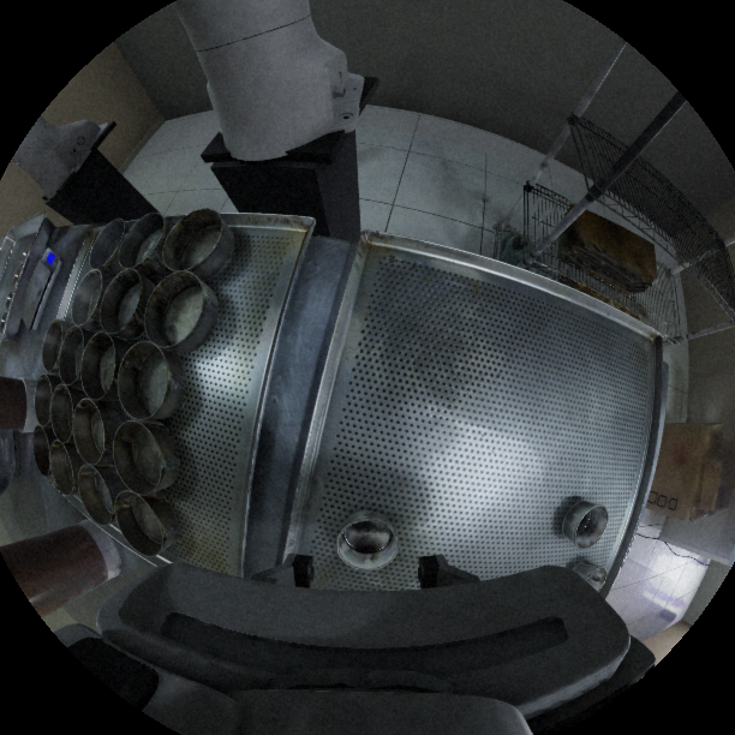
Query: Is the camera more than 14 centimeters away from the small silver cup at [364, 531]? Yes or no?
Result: yes
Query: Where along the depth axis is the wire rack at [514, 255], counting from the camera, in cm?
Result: Roughly 90.5 centimeters.
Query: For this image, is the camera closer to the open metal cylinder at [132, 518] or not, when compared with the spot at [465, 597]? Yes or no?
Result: no
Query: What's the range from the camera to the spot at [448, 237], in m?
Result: Roughly 1.205 meters from the viewpoint.
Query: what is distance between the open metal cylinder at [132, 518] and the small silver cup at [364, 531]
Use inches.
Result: Estimated: 9.1 inches.
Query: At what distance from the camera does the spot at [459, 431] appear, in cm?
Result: It's about 20.1 centimeters away.
